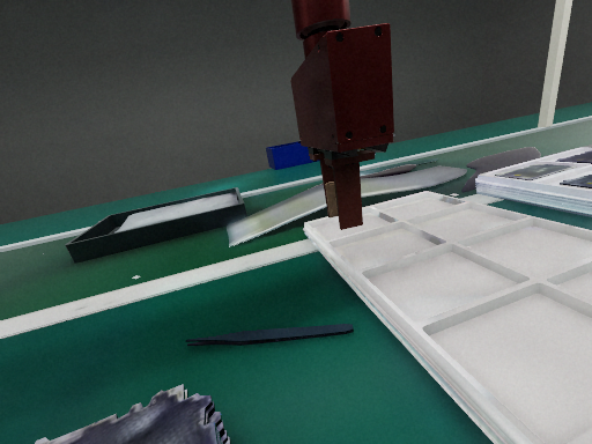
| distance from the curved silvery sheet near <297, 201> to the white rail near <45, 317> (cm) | 40 |
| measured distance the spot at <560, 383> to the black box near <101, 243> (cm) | 60 |
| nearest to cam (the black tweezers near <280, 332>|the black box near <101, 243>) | black tweezers |
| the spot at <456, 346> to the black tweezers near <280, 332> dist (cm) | 12 |
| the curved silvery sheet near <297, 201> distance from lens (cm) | 53 |
